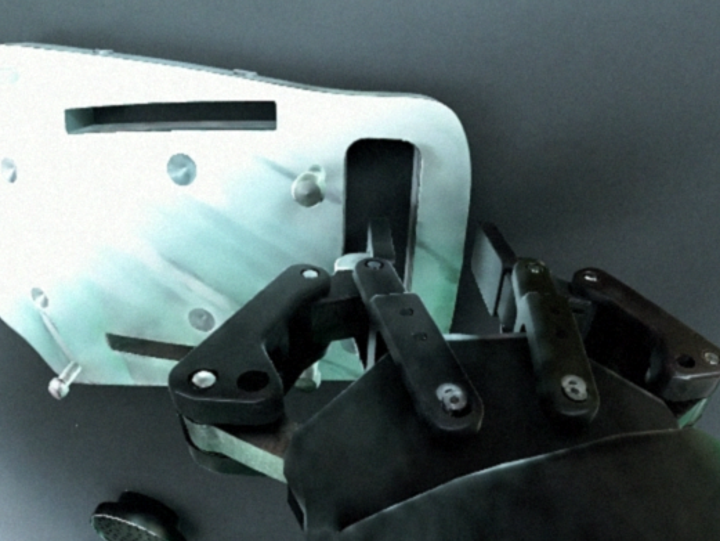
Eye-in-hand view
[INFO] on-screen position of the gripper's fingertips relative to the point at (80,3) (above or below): Below
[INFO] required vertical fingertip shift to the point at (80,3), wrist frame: Up 11 centimetres
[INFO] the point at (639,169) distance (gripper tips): 11 centimetres
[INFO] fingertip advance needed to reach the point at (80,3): 2 centimetres
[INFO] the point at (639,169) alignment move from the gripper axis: Right 11 centimetres, up 3 centimetres
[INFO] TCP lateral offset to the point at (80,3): Left 16 centimetres
